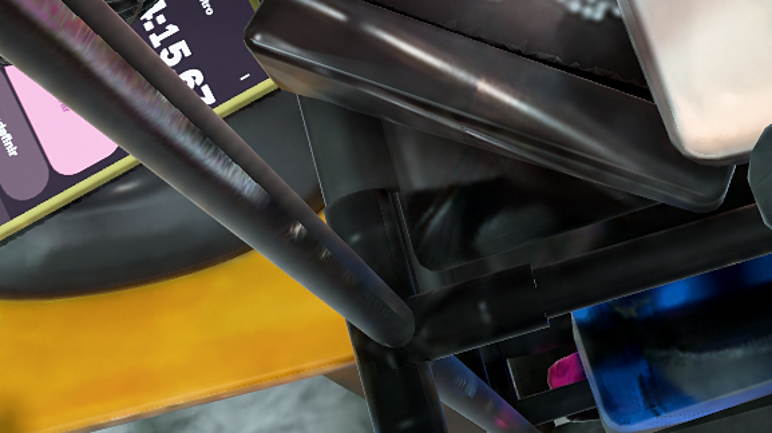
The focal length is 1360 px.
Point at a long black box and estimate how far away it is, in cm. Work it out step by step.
Position in the image: (431, 68)
Endpoints: (250, 19), (728, 187)
Apparent span = √((728 - 250)² + (187 - 19)²) = 507 px
Real span ≈ 14.4 cm
Depth = focal length · real span / apparent span = 1360 · 14.4 / 507 = 38.6 cm
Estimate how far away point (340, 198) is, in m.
0.405
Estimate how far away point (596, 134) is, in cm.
38.6
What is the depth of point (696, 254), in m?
0.389
